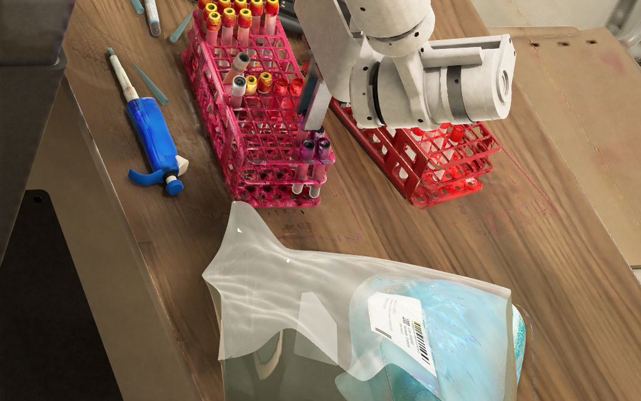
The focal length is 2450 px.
The straight-line distance between the red-yellow capped tube at pixel (245, 26) and the pink tube rack at pixel (238, 174) is 0.19 m.
In this image, the depth of the spot at pixel (343, 233) is roughly 2.74 m.
The photo places the red-yellow capped tube at pixel (245, 26) at a depth of 2.79 m.
